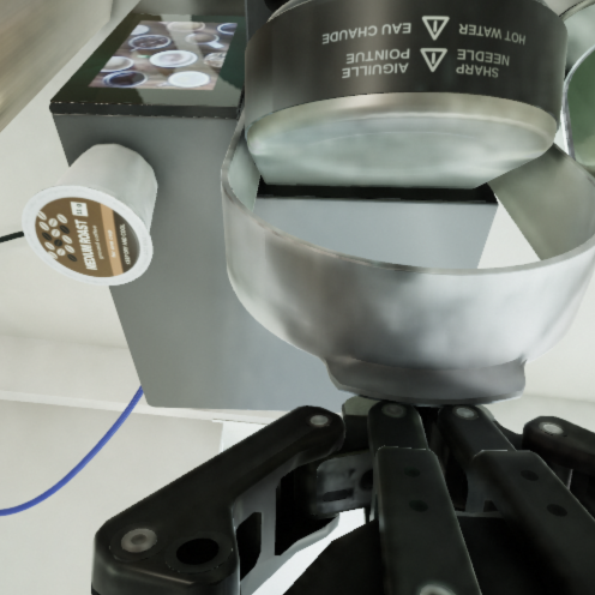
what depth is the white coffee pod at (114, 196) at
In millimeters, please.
192 mm
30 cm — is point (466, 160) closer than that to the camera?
yes
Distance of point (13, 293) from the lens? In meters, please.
0.761 m
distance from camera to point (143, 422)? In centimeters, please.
78.7 cm
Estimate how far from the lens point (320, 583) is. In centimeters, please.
7.9 cm
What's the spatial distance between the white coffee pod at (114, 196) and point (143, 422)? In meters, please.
0.657 m
